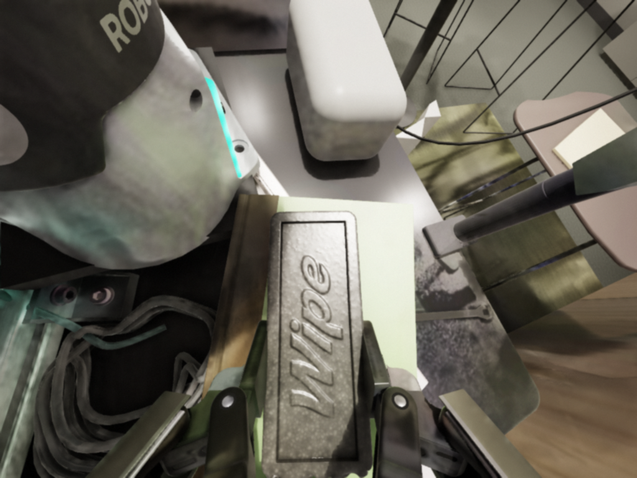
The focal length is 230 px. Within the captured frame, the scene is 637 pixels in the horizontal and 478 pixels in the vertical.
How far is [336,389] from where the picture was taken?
0.11 m

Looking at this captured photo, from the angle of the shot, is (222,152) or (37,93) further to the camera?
(222,152)

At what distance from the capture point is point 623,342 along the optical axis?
2.627ft

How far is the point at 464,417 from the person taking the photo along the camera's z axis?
71 millimetres

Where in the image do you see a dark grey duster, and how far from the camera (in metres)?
(311, 417), 0.105 metres

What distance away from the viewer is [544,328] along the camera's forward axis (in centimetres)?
110.7

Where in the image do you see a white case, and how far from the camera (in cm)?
[331, 65], 21.3 cm

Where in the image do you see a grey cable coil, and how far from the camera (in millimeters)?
(51, 444), 150 millimeters

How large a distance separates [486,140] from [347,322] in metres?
0.33

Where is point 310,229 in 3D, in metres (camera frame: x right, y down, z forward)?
(-0.004, -0.005, 0.128)

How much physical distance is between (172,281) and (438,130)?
187.1 cm

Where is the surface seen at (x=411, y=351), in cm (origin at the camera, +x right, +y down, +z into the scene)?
(6.3, 7.6, 15.2)

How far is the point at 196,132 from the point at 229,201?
0.07 m

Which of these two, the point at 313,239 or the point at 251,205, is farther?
the point at 251,205

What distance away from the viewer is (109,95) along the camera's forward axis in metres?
0.08

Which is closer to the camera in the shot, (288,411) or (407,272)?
(288,411)

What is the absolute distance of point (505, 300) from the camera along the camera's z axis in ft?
4.11

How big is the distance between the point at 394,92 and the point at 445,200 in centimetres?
138.4

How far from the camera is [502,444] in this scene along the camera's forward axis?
0.212ft

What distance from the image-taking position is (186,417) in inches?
2.96
